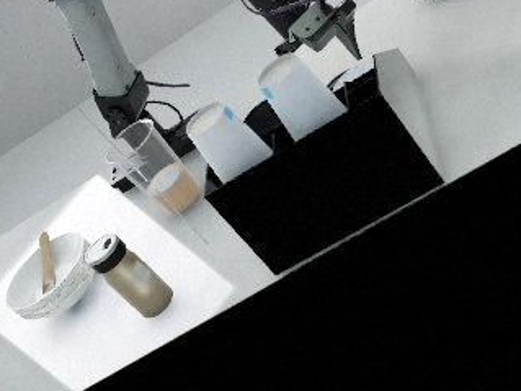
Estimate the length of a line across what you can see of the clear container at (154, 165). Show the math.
Actual span ≈ 15.7 cm
Opposite edges: (121, 132), (192, 204)
Span in pixels = √((192 - 121)² + (204 - 132)²) = 101 px
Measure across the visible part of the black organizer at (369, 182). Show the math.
Actual span ≈ 29.5 cm
Opposite edges: (236, 232), (424, 108)
Span in pixels = √((424 - 236)² + (232 - 108)²) = 225 px
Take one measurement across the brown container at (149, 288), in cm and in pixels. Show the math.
Actual span ≈ 5.4 cm
Opposite edges: (125, 299), (153, 270)
Span in pixels = √((153 - 125)² + (299 - 270)²) = 40 px
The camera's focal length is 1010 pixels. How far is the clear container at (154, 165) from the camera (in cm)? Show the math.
Depth = focal length × actual span / span in pixels = 1010 × 15.7 / 101 = 157.0 cm
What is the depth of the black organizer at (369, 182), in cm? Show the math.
Depth = focal length × actual span / span in pixels = 1010 × 29.5 / 225 = 132.4 cm
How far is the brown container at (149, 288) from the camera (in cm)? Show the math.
Depth = focal length × actual span / span in pixels = 1010 × 5.4 / 40 = 136.3 cm
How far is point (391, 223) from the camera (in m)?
1.258
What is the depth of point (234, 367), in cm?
138.0
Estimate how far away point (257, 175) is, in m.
1.213
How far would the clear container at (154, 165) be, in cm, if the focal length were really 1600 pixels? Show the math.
Depth = focal length × actual span / span in pixels = 1600 × 15.7 / 101 = 248.7 cm
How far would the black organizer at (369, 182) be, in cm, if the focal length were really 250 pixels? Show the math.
Depth = focal length × actual span / span in pixels = 250 × 29.5 / 225 = 32.8 cm
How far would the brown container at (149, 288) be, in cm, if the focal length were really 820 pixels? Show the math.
Depth = focal length × actual span / span in pixels = 820 × 5.4 / 40 = 110.7 cm
